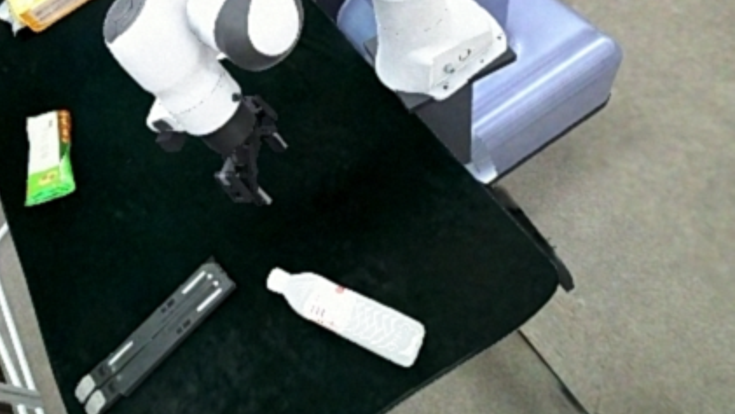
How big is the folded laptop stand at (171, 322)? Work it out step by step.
Real size ≈ 27.5 cm
Opposite edges: (85, 405), (224, 272)
Apparent size = sqrt((224 - 85)^2 + (405 - 272)^2) = 192 px
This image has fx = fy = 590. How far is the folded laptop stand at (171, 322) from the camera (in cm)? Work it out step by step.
Distance = focal length * real size / apparent size = 590 * 27.5 / 192 = 84.5 cm
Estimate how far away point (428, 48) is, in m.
0.914
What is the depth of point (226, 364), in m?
0.854
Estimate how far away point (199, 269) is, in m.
0.926
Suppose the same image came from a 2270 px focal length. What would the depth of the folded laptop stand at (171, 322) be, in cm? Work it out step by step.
Distance = focal length * real size / apparent size = 2270 * 27.5 / 192 = 325.1 cm
